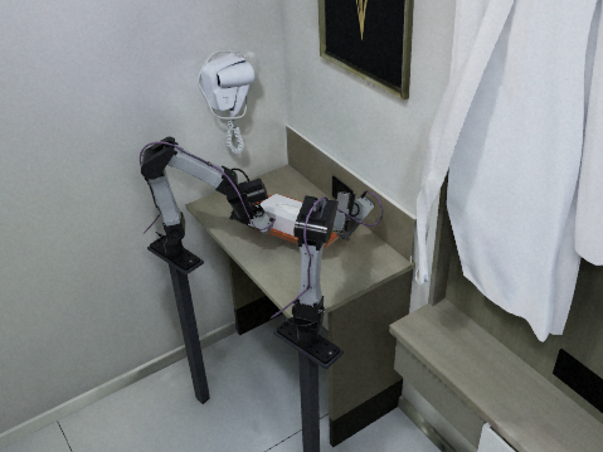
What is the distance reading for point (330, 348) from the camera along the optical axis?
198.5 centimetres

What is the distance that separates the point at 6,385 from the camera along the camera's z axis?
2573 mm

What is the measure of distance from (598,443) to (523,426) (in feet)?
0.622

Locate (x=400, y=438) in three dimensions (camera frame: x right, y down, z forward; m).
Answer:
(0.391, 0.837, 2.675)

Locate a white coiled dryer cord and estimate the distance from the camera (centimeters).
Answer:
[228, 139], 252.5 centimeters

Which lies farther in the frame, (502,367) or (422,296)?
(422,296)

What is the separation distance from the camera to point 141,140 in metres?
2.359

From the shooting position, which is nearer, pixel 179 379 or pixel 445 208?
pixel 445 208

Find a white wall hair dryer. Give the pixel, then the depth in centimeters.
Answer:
(227,78), 232.4 centimeters

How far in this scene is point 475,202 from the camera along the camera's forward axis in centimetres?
172.0

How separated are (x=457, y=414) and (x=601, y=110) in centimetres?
106.4

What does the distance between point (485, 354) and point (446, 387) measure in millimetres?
152

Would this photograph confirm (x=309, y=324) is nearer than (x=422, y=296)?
Yes

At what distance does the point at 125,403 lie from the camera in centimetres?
285.1

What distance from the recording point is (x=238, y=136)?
2.489m

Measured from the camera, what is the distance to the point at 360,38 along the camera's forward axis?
2079 mm

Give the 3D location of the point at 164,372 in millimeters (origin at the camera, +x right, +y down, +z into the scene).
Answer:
(-602, 640, 2977)

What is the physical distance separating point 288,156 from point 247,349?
908 mm

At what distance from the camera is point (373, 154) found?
227.5cm
